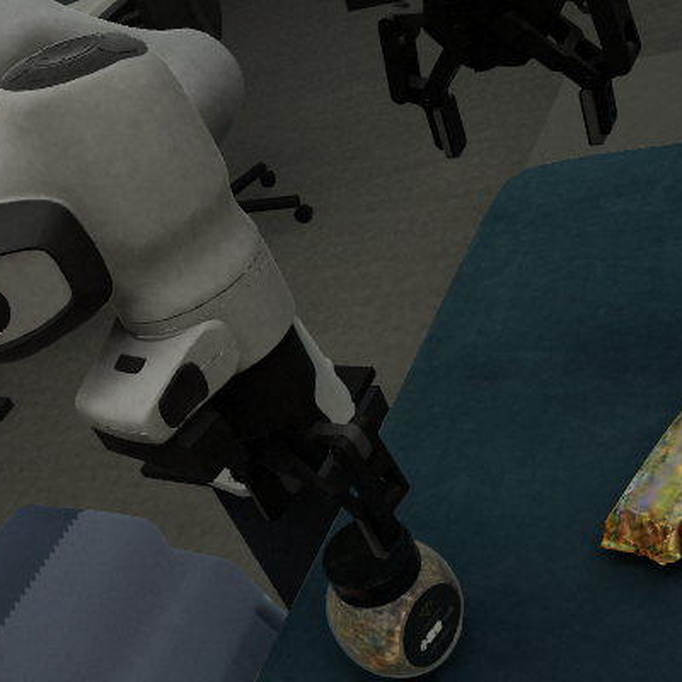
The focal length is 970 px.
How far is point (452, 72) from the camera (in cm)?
59.0
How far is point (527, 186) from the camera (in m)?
1.125
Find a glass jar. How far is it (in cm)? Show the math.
Position in the image: (384, 640)
Opposite edges: (342, 647), (460, 586)
Size in pixels = √((460 − 342)² + (647 − 586)²) = 133 px
Actual size ≈ 9.3 cm
Distance = focal length × actual size / size in pixels = 970 × 9.3 / 133 = 67.8 cm
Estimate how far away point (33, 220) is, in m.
0.448
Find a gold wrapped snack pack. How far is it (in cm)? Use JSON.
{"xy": [676, 481], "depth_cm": 68.1}
